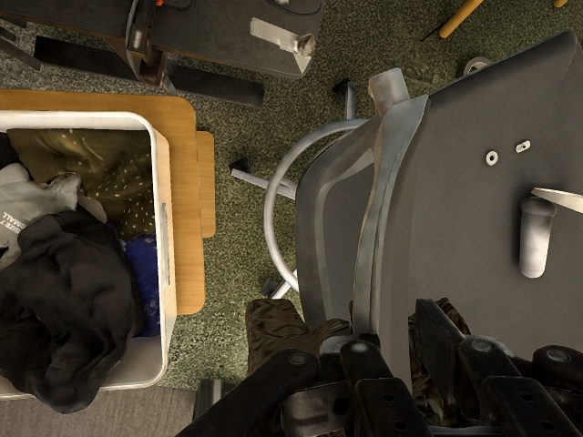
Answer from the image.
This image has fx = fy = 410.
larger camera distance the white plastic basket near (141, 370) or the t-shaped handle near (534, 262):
The t-shaped handle.
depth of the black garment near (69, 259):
18.7 in.
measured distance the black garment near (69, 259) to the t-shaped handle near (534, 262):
24.0 in.
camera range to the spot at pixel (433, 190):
22.4 in.
